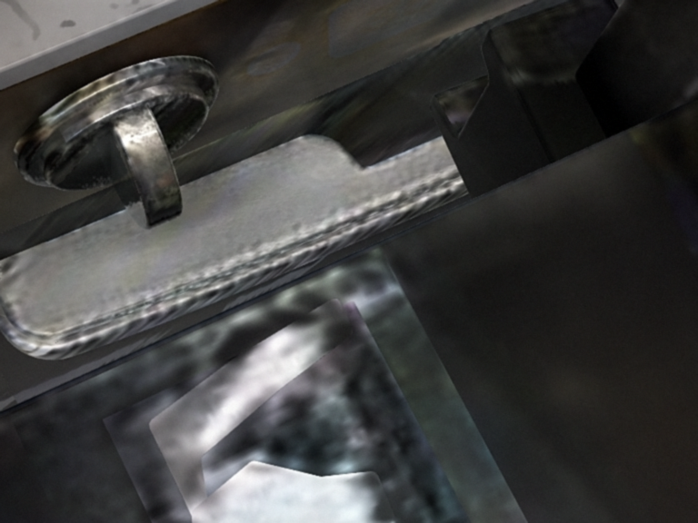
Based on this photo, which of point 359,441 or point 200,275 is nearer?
point 359,441

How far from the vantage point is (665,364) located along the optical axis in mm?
174

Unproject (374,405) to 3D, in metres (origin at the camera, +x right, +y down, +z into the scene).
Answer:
(0.003, 0.017, 0.168)

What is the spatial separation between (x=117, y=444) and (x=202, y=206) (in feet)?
0.980

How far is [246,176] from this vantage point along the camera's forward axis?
46.3 centimetres

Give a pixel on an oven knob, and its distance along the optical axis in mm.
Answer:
(156,121), 372 mm

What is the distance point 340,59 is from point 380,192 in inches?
2.31

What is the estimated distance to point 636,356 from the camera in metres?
0.174

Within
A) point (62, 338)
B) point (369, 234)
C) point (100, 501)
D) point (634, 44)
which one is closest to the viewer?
point (100, 501)

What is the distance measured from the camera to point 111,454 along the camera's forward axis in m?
0.163

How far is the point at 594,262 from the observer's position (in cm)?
17.7

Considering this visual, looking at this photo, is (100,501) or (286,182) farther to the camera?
(286,182)

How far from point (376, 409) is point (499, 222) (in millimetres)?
28

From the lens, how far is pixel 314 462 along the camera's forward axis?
165mm

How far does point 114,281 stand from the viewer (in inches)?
17.66

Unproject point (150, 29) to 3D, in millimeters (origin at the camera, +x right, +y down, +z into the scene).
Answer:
(-47, -55, 345)

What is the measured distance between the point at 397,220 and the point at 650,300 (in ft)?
0.979

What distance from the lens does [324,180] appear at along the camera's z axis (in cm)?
46.5
